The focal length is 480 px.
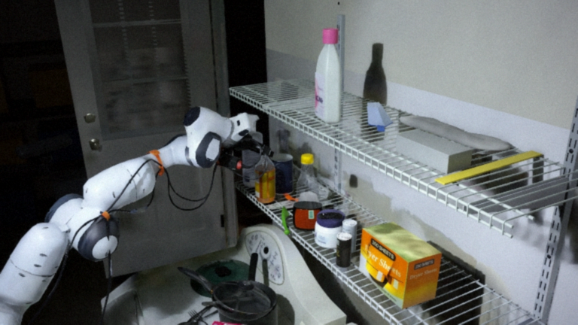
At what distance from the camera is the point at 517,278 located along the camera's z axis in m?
1.20

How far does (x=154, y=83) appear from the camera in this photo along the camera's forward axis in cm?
273.3

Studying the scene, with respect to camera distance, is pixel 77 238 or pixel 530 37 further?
pixel 77 238

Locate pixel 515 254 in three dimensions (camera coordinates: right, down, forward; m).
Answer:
(0.563, 0.229, 1.189)

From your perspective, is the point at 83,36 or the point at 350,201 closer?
the point at 350,201

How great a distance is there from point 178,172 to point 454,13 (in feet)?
7.00

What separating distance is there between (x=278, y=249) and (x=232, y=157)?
0.44m

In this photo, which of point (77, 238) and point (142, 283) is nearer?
point (77, 238)

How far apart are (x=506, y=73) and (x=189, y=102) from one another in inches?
81.07

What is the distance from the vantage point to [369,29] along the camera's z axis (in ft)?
4.94

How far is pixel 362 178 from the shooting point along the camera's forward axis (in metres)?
1.70

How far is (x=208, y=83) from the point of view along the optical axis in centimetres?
285.2

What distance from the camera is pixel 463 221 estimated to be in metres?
1.32

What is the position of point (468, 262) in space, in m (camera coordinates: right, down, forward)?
(0.499, 0.279, 1.333)

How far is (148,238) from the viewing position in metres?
3.06

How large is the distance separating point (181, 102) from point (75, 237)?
5.683 feet

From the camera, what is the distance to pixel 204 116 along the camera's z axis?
4.620ft
